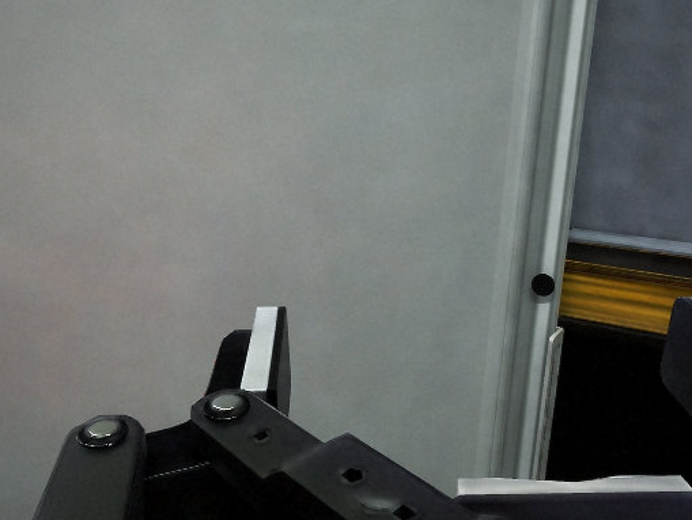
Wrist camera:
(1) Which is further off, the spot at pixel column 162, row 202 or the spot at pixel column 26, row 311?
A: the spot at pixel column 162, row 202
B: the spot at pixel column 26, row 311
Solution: B
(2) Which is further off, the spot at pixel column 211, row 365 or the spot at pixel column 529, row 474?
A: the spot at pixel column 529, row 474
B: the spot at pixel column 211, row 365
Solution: B
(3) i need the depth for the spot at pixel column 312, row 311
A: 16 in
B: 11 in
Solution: A
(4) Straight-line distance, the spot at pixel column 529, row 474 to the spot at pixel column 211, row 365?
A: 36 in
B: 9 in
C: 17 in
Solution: B
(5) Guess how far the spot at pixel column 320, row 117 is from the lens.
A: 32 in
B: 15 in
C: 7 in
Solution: B
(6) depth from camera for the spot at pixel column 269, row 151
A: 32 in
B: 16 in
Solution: B
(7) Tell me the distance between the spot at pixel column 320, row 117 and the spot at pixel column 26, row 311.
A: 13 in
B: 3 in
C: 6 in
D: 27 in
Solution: A
